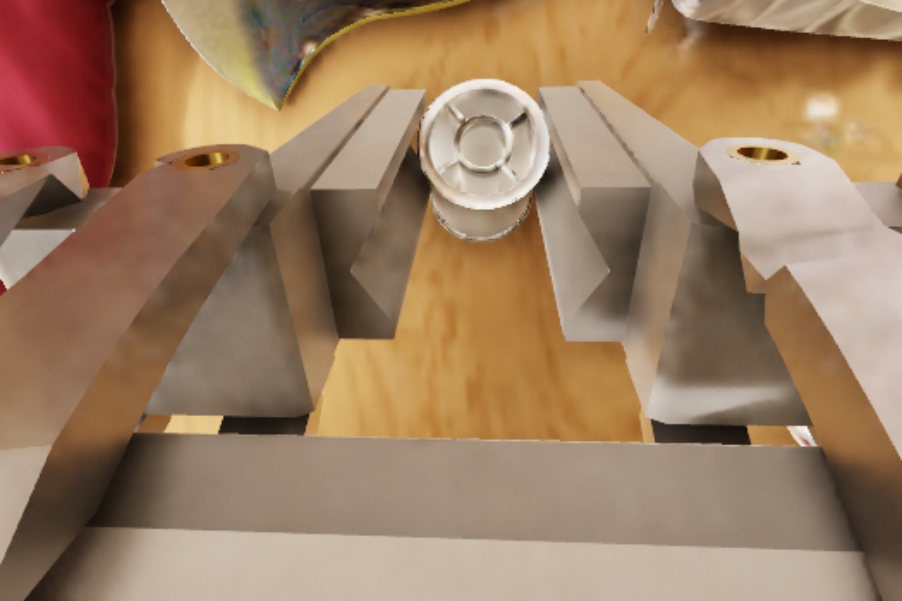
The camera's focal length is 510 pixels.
Question: Grasp planning: width of the thread spool? Report lengths in inches. Roughly is fine.
Answer: 1 inch

Question: What's the camera's distance to the thread spool? Report lengths in inches. Roughly is fine.
Answer: 4 inches

